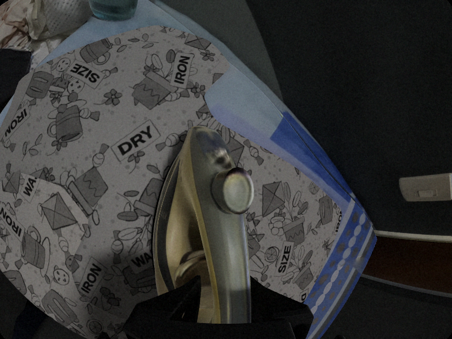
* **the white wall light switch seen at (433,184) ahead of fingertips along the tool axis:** 5.2 centimeters
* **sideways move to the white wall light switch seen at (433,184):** 34.8 centimeters right
